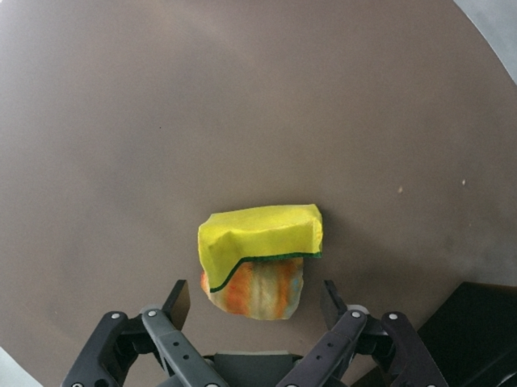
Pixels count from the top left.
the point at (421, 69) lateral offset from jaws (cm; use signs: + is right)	13.4
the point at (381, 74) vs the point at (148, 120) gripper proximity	point at (148, 120)
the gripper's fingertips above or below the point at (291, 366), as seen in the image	above
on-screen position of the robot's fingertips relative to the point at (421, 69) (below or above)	below
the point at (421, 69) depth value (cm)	15.6
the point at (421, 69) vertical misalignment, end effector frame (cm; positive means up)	16.1
